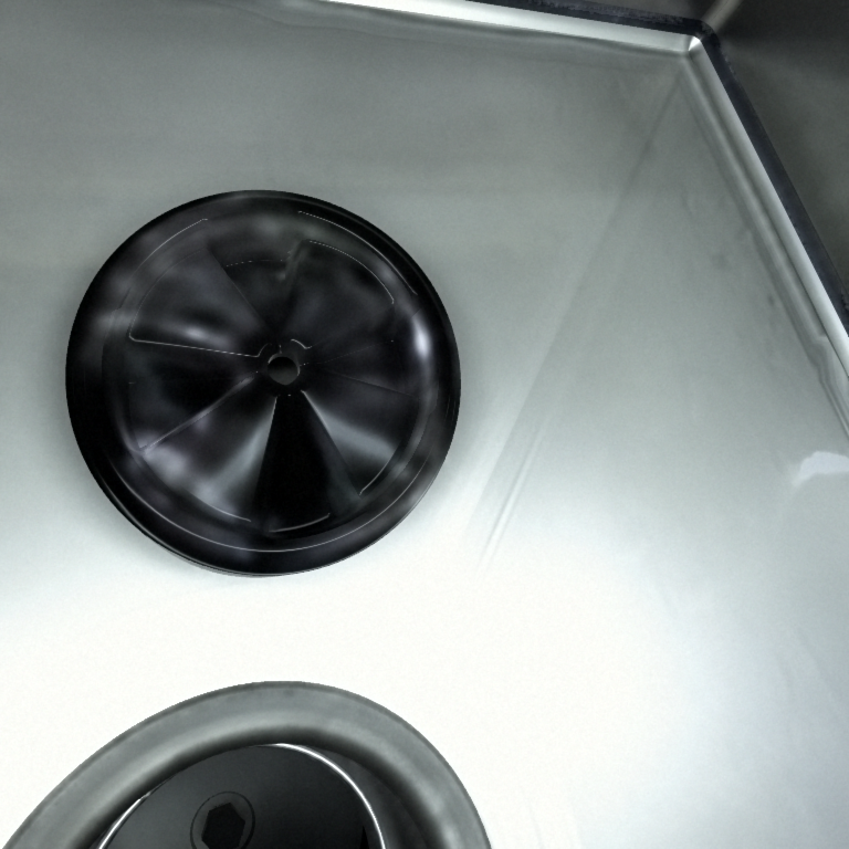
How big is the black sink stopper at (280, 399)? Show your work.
Real span ~ 8.6 cm
Edges: (123, 242), (402, 521)
Span in pixels = sqrt((402 - 123)**2 + (521 - 242)**2) = 395 px
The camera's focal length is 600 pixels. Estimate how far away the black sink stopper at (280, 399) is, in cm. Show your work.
Distance from the camera = focal length * real span / span in pixels = 600 * 8.6 / 395 = 13.1 cm
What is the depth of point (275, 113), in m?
0.188
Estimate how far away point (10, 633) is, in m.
0.125
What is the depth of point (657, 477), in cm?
19.5
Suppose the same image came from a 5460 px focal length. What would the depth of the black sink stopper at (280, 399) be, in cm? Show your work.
Distance from the camera = focal length * real span / span in pixels = 5460 * 8.6 / 395 = 118.9 cm
